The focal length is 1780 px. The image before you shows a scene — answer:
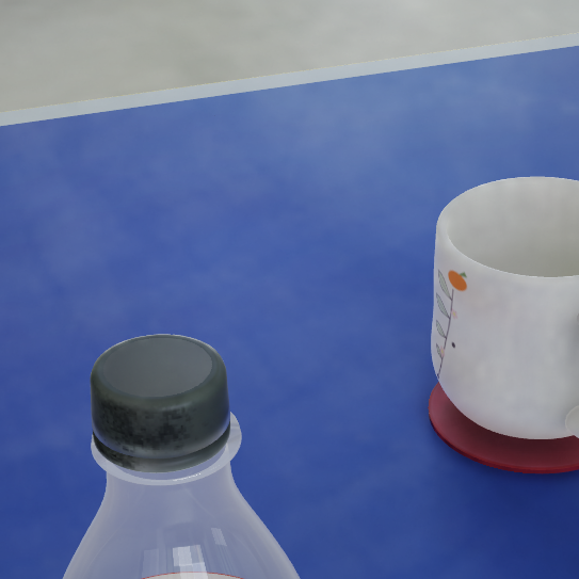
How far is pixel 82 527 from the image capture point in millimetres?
725

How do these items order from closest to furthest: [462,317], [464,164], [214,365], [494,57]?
1. [214,365]
2. [462,317]
3. [464,164]
4. [494,57]

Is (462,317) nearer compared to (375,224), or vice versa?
(462,317)

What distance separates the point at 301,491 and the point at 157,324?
150 mm

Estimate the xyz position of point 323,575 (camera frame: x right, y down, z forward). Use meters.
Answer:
(0.013, 0.111, 0.697)

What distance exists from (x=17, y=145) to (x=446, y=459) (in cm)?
38.5

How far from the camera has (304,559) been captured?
0.70 metres

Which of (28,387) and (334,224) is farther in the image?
(334,224)

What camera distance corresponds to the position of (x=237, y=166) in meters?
1.00

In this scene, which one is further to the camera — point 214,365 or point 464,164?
point 464,164

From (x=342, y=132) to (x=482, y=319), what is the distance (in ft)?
1.10

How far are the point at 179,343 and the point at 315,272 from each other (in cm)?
51.3

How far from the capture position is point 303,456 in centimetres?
76.4

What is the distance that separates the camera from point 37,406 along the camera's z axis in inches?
31.53

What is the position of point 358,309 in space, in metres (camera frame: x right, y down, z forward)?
(0.034, 0.010, 0.868)

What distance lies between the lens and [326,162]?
1007 millimetres

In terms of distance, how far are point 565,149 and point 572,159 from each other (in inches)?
0.49

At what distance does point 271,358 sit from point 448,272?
0.424 ft

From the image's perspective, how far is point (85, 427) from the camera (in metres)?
0.79

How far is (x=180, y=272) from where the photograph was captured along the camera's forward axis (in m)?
0.90

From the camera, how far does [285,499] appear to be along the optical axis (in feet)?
2.42

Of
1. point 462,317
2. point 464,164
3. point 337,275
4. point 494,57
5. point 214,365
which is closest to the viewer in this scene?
point 214,365

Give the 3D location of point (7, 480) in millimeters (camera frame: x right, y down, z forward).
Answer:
(-119, 81, 754)
